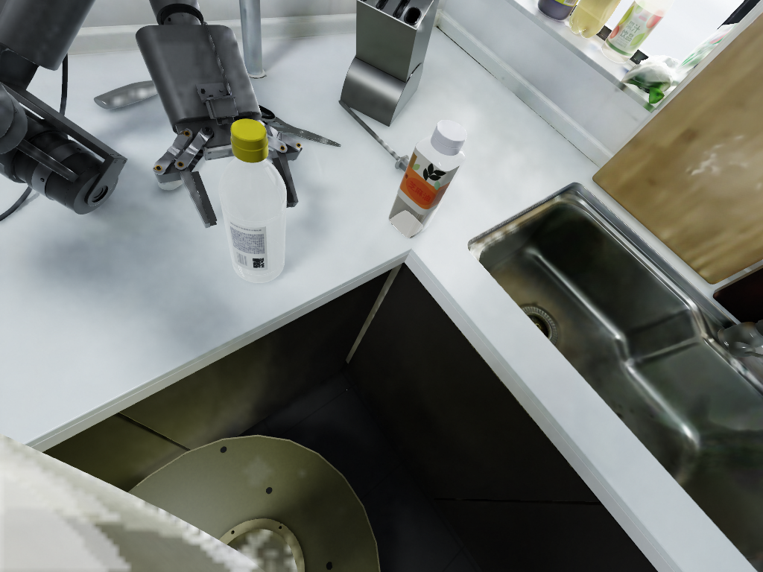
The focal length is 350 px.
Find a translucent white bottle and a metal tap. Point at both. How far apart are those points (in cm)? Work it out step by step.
Translucent white bottle: pixel (247, 232), depth ≈ 35.7 cm
Metal tap: pixel (732, 339), depth ≈ 63.8 cm
Gap across the image ≈ 79.3 cm
Depth gap = 63.8 − 35.7 = 28.1 cm
Total distance = √(gap across the image² + depth gap²) = √(79.3² + 28.1²) = 84.1 cm
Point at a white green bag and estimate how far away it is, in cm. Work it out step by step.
Pixel: (648, 77)
Opposite edges: (634, 66), (667, 90)
Span in pixels = √((667 − 634)² + (90 − 66)²) = 41 px
True span ≈ 8.4 cm
Depth = focal length × true span / span in pixels = 350 × 8.4 / 41 = 71.7 cm
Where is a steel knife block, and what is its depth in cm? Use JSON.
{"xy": [390, 27], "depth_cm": 56.5}
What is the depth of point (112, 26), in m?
0.593
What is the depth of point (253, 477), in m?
0.736
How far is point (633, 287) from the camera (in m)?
0.760
